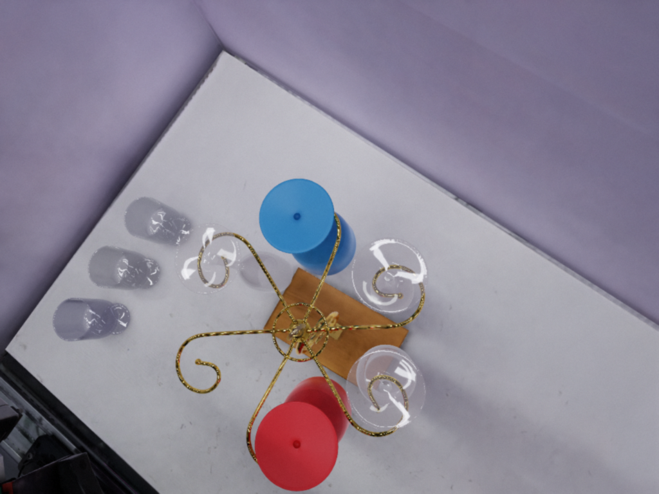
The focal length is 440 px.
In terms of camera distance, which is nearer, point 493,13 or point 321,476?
point 493,13

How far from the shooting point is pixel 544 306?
709 mm

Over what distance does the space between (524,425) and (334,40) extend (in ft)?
2.062

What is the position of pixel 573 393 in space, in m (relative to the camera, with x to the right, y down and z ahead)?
(0.381, 0.229, 0.684)

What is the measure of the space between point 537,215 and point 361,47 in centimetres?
33.5

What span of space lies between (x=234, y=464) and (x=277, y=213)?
20.04 inches

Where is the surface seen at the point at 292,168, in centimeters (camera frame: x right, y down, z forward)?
(-6.8, -14.4, 80.1)

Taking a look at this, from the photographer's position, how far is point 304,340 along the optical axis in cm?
43.2

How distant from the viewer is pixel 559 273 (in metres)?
0.713

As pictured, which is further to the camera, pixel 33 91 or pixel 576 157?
pixel 33 91

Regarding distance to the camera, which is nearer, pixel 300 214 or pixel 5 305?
pixel 300 214

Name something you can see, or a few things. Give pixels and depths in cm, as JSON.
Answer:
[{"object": "clear wine glass", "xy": [389, 286], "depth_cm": 40.5}, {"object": "red wine glass", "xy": [313, 420], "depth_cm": 39.6}, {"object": "wine glass rack", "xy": [331, 316], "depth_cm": 58.3}]

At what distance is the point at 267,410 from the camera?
74.0 cm

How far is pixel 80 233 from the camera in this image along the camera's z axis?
2.788 feet

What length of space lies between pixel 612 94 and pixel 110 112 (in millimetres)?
718

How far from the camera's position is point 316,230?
424 mm

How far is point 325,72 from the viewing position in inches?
25.27

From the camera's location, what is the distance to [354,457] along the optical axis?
711 millimetres
